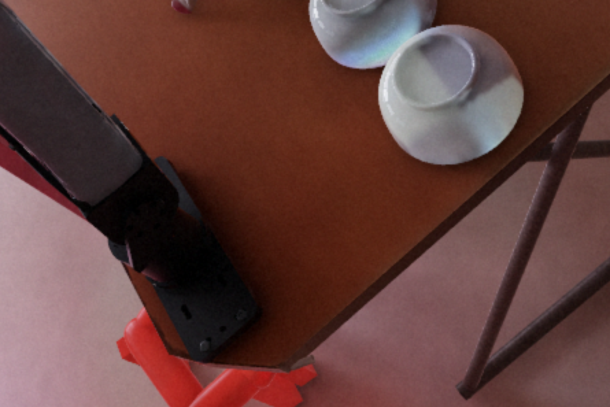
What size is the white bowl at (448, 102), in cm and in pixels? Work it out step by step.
Actual size ≈ 10.9 cm
Opposite edges: (390, 134), (508, 55)
Size in pixels = sqrt((508 - 390)^2 + (134 - 55)^2) = 142 px
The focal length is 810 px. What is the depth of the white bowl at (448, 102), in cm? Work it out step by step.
Depth = focal length * actual size / size in pixels = 810 * 10.9 / 142 = 62.2 cm
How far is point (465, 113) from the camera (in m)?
0.61
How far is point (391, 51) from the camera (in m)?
0.70
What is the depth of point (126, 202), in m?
0.59
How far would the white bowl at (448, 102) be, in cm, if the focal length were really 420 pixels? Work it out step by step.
Depth = focal length * actual size / size in pixels = 420 * 10.9 / 142 = 32.2 cm
